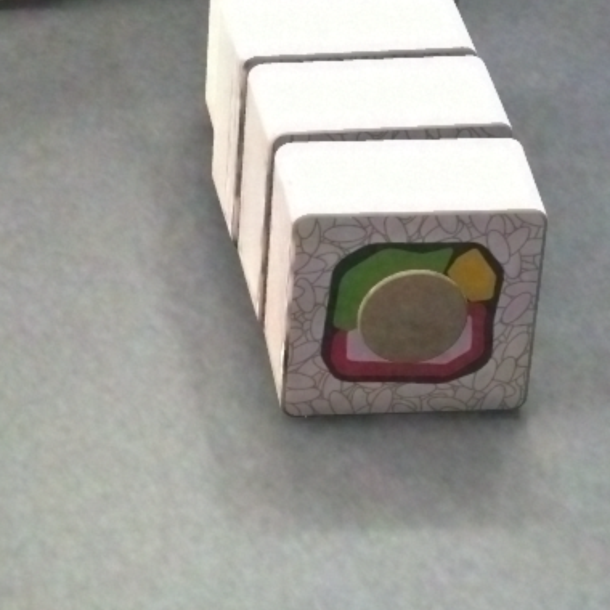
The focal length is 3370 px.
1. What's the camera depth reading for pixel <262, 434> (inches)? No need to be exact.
20 inches, roughly.
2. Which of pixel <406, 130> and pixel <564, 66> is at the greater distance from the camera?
It would be pixel <564, 66>.
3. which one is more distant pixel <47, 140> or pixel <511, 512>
pixel <47, 140>
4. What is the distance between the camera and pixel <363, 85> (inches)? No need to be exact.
The camera is 20 inches from pixel <363, 85>.
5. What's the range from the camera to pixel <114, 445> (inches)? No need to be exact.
It's about 19 inches away.
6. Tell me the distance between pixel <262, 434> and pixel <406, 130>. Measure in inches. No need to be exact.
Around 2 inches.
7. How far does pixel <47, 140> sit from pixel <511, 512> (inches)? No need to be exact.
5 inches
